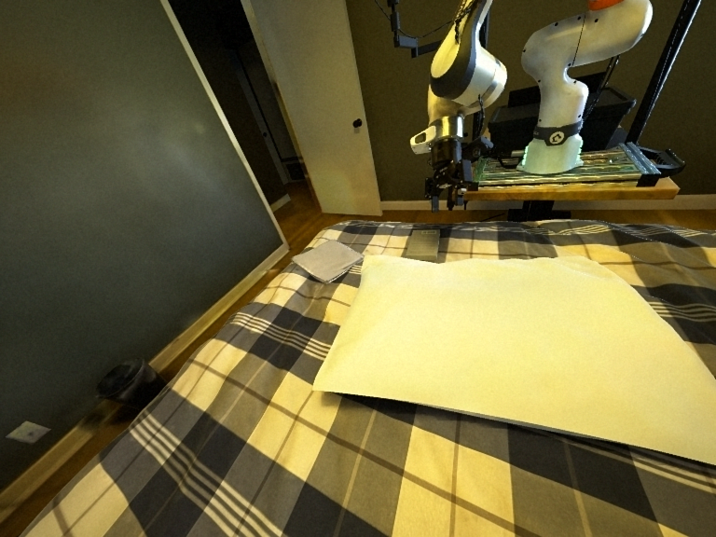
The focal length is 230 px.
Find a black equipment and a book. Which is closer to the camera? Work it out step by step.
Black equipment: pixel (519, 97), depth: about 113.7 cm
Book: pixel (429, 243), depth: about 83.9 cm
Compare the depths: 83.9 < 113.7
Closer to the camera: book
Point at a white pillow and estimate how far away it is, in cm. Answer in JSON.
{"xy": [649, 391], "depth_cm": 34.6}
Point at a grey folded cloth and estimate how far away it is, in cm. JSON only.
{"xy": [321, 266], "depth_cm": 85.4}
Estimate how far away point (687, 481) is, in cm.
31.8
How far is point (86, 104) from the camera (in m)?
1.160
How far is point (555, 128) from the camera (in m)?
0.718
